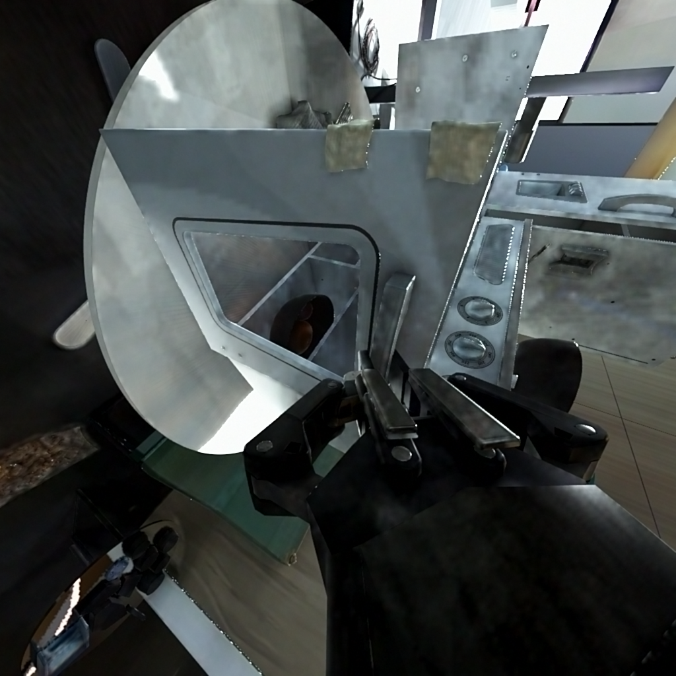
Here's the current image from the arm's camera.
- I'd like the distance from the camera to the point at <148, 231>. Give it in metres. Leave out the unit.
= 0.301
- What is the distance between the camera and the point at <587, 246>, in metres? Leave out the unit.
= 0.461
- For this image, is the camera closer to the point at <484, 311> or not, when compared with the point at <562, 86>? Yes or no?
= yes
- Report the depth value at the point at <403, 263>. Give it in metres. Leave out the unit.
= 0.138
